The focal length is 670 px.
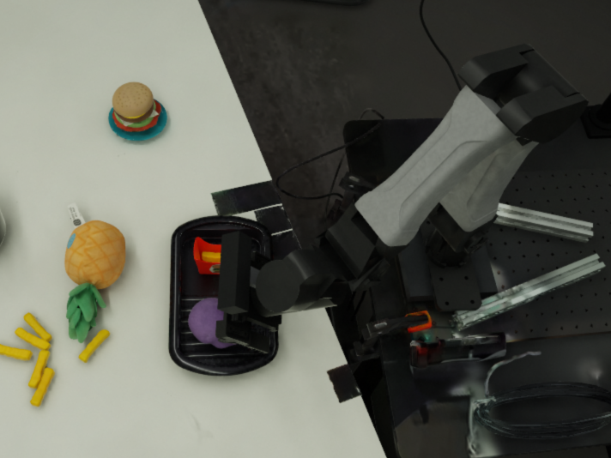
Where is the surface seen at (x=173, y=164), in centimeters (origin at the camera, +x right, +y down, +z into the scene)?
(-22.1, -10.9, 112.6)

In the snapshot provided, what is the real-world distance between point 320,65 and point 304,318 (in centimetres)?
151.2

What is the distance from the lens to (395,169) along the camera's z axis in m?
1.167

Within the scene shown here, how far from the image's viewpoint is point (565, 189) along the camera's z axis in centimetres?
117.0

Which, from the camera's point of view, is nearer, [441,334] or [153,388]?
[153,388]

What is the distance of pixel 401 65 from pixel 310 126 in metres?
0.450

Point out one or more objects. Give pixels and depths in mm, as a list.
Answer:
- yellow fry (93, 342): 942 mm
- toy hamburger (140, 104): 1096 mm

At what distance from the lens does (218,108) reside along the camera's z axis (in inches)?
47.16

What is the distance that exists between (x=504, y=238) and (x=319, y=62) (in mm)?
1413

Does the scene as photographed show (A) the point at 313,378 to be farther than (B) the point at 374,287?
No

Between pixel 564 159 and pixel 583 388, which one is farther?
pixel 564 159

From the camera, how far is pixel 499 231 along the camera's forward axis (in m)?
1.112

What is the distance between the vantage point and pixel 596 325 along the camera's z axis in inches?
41.10

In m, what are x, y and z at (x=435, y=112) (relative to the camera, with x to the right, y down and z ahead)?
(0.446, -0.398, 2.300)

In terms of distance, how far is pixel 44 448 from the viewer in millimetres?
875

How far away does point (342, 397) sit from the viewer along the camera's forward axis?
3.142 ft

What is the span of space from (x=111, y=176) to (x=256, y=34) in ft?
4.688

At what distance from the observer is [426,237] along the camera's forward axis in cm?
105.2
